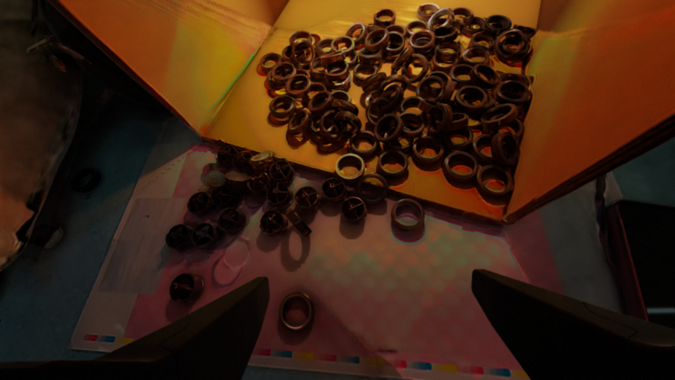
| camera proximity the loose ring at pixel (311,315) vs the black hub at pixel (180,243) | the loose ring |
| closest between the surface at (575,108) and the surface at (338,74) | the surface at (575,108) |
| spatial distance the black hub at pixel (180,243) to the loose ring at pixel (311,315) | 16.4 centimeters |
